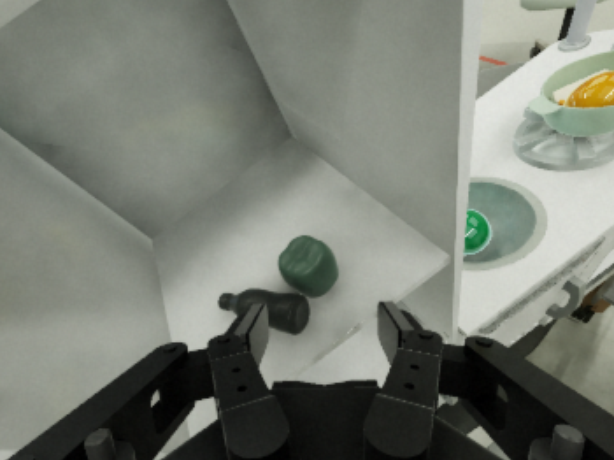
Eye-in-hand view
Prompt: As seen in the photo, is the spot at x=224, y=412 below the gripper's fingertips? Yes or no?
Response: Yes.

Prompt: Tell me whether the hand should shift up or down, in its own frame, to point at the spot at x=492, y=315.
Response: It's down in the gripper's frame.

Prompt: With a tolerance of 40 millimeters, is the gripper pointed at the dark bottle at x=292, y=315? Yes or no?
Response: yes

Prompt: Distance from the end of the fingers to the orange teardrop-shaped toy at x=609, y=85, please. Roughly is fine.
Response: It measures 43 centimeters.

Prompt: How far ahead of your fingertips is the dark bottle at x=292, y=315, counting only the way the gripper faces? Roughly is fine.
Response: Approximately 5 centimeters.

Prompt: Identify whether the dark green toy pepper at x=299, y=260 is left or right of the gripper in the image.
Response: The dark green toy pepper at x=299, y=260? left.

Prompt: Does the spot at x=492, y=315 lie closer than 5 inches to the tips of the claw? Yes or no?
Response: no

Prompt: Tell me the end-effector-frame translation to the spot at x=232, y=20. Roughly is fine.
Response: Move the gripper 9 centimeters left, 24 centimeters up and 19 centimeters forward.

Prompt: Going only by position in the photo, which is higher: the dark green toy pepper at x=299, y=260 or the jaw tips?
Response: The dark green toy pepper at x=299, y=260 is higher in the photo.

